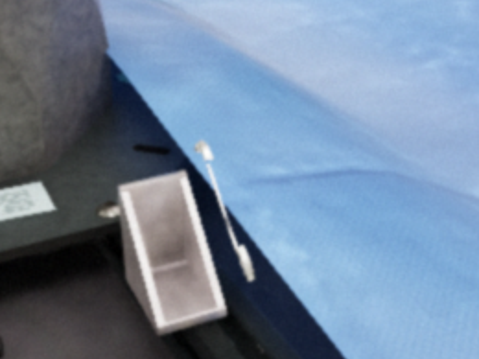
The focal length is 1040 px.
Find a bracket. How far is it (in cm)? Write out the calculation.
Location: (155, 223)
Edges: (143, 180), (186, 327)
Size in pixels = √((186 - 143)² + (327 - 180)²) = 153 px
Actual size ≈ 3.9 cm
Depth = focal length · actual size / size in pixels = 1040 · 3.9 / 153 = 26.5 cm
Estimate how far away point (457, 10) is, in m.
0.534
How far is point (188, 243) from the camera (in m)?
0.280
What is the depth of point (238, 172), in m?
0.307
